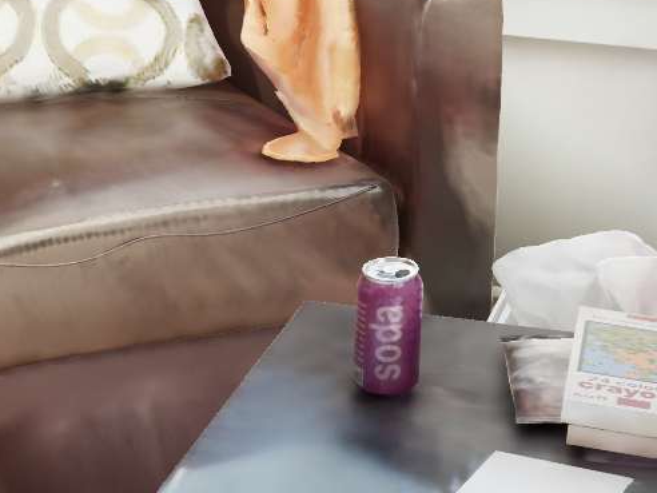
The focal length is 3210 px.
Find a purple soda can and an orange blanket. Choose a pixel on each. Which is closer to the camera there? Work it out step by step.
Purple soda can: at (390, 295), depth ≈ 294.8 cm
Orange blanket: at (317, 80), depth ≈ 356.7 cm
Compare the depths: 294.8 < 356.7
Closer: purple soda can
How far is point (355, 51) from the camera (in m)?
3.56
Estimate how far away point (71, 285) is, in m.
3.38
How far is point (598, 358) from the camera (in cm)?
294.1
